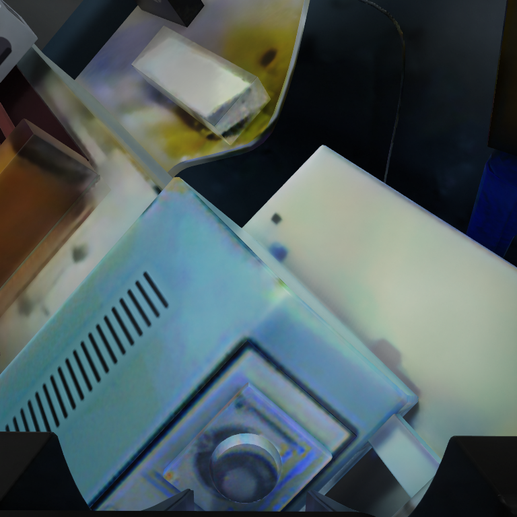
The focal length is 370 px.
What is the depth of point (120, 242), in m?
0.21
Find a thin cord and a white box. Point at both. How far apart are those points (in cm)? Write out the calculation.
Thin cord: at (401, 36), depth: about 48.7 cm
White box: at (226, 114), depth: about 43.5 cm
Difference in the image plane: about 25.6 cm
Depth difference = 48.7 - 43.5 = 5.2 cm
Total distance = sqrt(difference in the image plane^2 + depth difference^2) = sqrt(25.6^2 + 5.2^2) = 26.1 cm
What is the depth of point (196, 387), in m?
0.16
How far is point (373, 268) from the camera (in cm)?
24.5
